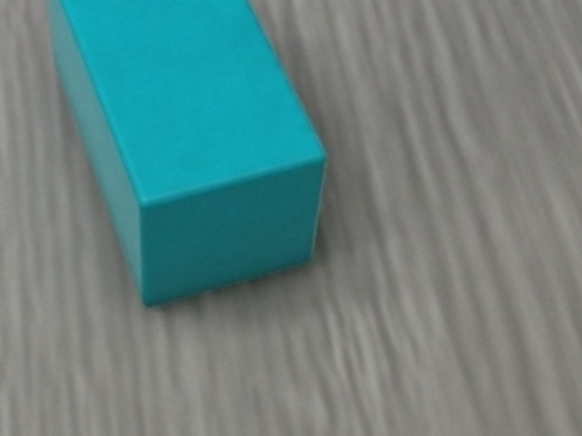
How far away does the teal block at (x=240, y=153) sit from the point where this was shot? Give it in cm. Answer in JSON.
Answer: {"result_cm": 17.6}
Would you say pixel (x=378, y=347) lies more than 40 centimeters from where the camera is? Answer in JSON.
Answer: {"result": false}
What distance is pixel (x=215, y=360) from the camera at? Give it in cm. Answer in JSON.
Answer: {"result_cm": 18.7}
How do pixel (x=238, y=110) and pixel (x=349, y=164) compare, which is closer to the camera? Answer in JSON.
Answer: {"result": "pixel (x=238, y=110)"}
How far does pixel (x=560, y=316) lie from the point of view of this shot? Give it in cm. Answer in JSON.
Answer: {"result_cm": 19.5}
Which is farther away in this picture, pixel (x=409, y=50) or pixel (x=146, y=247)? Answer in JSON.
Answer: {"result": "pixel (x=409, y=50)"}
